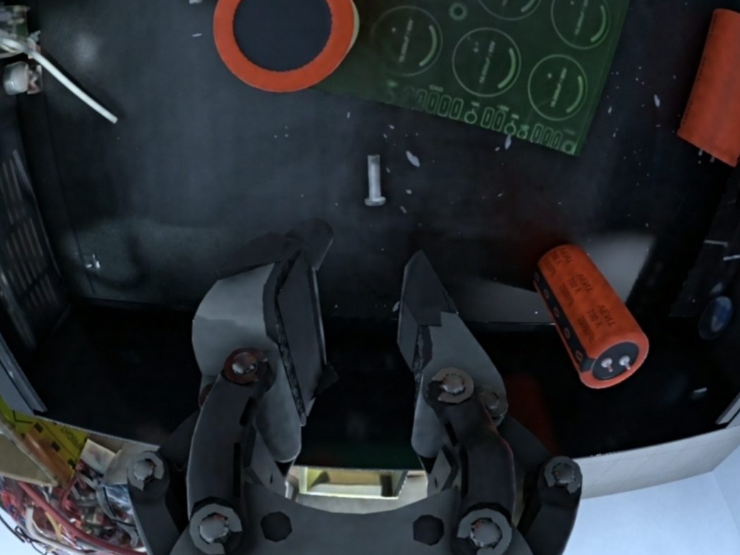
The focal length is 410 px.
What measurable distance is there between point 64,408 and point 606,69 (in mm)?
318

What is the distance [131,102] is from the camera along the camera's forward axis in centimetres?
15.7

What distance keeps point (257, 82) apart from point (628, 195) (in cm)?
19.1

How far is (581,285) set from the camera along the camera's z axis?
0.175 m

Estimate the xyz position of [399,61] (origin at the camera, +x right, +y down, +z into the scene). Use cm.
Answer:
(1.2, -8.8, 15.1)

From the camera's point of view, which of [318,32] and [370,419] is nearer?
[318,32]

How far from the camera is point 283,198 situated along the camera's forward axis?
18.8cm

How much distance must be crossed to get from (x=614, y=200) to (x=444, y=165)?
0.317 ft

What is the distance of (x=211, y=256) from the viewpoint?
20.7cm

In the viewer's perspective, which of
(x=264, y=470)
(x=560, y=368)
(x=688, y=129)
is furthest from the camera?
(x=560, y=368)

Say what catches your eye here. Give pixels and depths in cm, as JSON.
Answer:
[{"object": "metal fastener", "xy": [375, 165], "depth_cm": 17.5}, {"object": "orange capacitor", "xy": [589, 329], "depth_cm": 15.7}]

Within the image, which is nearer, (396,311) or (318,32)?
(318,32)

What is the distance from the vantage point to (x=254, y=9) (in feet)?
0.266

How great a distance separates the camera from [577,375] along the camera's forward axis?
8.60 inches

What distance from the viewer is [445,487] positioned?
0.075 meters

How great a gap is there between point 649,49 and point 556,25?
53mm

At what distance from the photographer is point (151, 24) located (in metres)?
0.137

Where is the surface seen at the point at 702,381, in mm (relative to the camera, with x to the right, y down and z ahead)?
(230, 73, 212)
